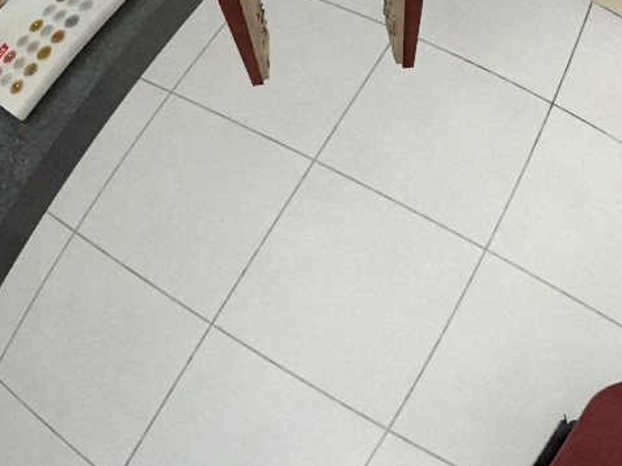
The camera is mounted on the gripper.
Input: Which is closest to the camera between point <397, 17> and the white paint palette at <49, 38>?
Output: Point <397, 17> sits closer.
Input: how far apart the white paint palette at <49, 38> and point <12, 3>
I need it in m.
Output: About 0.064 metres, straight-line.
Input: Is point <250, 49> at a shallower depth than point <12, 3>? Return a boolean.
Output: true
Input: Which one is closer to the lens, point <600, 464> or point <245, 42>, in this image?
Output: Point <245, 42>, I think.
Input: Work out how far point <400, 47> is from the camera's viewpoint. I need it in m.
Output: About 0.146 metres from the camera.
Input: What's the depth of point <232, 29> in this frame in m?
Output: About 0.135 metres from the camera.
